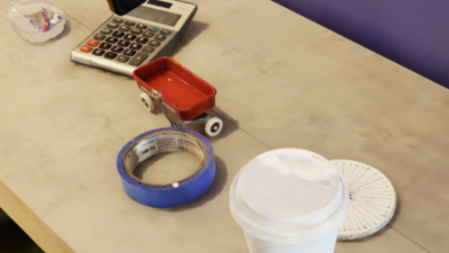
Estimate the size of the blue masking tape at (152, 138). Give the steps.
Actual size ~ 9.3 cm
Edge pixels: (119, 179), (214, 155)
Size in the image = sqrt((214 - 119)**2 + (179 - 155)**2) = 98 px
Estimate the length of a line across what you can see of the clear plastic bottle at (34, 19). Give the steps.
Actual size ~ 4.8 cm
Edge pixels: (34, 2), (36, 42)
Size in the image = sqrt((36 - 34)**2 + (42 - 2)**2) = 40 px
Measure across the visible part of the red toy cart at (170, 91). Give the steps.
Actual size ~ 11.9 cm
Edge pixels: (135, 68), (222, 126)
Size in the image = sqrt((222 - 135)**2 + (126 - 68)**2) = 105 px
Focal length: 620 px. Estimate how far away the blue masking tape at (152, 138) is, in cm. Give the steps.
Distance from the camera = focal length * actual size / size in the image = 620 * 9.3 / 98 = 58.8 cm
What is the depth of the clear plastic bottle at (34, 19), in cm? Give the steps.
Distance from the camera = focal length * actual size / size in the image = 620 * 4.8 / 40 = 74.4 cm
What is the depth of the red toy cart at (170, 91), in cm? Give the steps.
Distance from the camera = focal length * actual size / size in the image = 620 * 11.9 / 105 = 70.3 cm
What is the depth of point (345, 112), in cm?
70.7
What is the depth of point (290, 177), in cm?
46.2
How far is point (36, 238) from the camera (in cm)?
66.4
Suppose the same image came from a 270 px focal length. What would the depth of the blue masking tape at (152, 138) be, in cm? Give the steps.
Distance from the camera = focal length * actual size / size in the image = 270 * 9.3 / 98 = 25.6 cm
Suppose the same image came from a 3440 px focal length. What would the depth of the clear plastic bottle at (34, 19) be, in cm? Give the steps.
Distance from the camera = focal length * actual size / size in the image = 3440 * 4.8 / 40 = 412.8 cm
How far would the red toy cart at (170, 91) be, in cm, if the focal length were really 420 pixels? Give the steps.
Distance from the camera = focal length * actual size / size in the image = 420 * 11.9 / 105 = 47.6 cm
